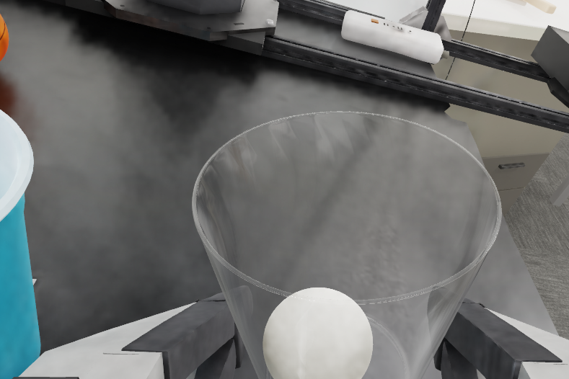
real distance the socket strip at (409, 39) to the clear glass at (412, 223): 51.4 cm
the socket strip at (409, 39) maximum length: 15.8 cm
the clear glass at (412, 223) distance from lens: 15.0 cm
